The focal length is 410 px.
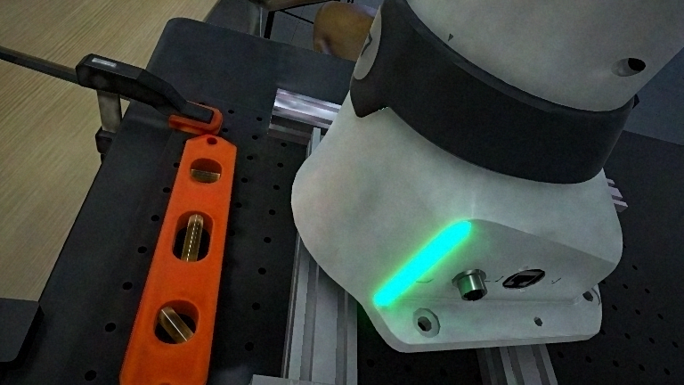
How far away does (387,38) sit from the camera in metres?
0.17

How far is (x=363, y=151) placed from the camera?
19.8 cm

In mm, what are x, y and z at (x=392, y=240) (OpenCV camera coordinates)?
(24, 23, 200)

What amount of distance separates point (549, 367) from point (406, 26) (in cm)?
23.6

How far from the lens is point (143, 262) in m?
0.26

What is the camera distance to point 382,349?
0.27m

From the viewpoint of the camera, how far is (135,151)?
324 mm

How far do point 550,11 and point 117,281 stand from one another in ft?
0.83

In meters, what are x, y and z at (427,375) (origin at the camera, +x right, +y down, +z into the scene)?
(0.055, 0.118, 0.265)

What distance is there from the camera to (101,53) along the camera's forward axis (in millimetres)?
561

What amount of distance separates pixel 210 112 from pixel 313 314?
19.1 cm

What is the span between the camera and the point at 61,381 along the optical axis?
204 mm

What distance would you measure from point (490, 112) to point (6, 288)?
0.40 metres

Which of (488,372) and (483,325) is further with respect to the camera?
(488,372)

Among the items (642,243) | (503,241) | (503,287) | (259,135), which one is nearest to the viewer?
(503,241)

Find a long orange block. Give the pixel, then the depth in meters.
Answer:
[208, 152], 0.304 meters

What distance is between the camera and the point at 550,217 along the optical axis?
0.19 meters

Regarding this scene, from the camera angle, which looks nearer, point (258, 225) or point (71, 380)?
point (71, 380)
